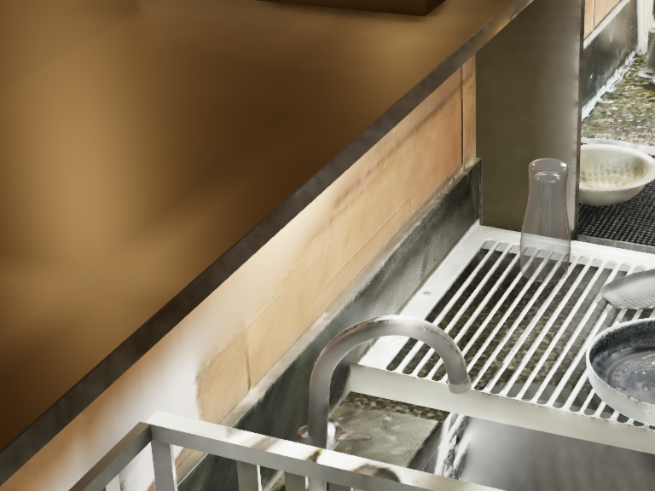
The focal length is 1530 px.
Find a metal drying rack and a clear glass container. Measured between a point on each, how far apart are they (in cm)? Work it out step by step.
Metal drying rack: at (502, 411), depth ≈ 158.0 cm
Clear glass container: at (547, 239), depth ≈ 178.8 cm
Difference in the image plane ≈ 19.5 cm
Depth difference = 178.8 - 158.0 = 20.8 cm
Distance = √(difference in the image plane² + depth difference²) = √(19.5² + 20.8²) = 28.5 cm
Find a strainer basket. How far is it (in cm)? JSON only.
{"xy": [607, 176], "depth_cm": 207.8}
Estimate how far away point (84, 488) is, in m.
1.134
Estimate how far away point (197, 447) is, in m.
1.195
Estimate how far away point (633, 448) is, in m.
1.529
